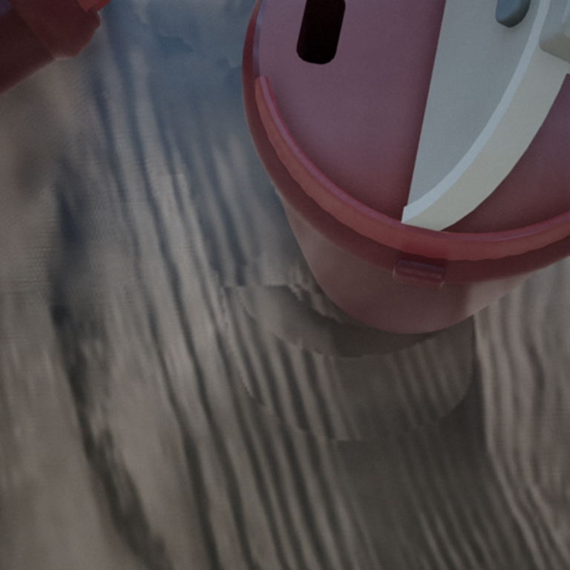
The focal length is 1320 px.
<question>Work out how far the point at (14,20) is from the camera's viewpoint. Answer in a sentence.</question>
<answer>I'd say 34 centimetres.</answer>
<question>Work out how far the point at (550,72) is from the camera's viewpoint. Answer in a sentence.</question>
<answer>I'd say 22 centimetres.</answer>
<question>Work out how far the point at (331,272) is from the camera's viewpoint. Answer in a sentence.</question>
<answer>I'd say 32 centimetres.</answer>
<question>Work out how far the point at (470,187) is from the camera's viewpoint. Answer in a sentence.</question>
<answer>I'd say 23 centimetres.</answer>
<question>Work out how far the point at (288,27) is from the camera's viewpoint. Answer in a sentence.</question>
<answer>I'd say 26 centimetres.</answer>
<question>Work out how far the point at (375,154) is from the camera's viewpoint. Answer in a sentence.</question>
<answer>I'd say 26 centimetres.</answer>
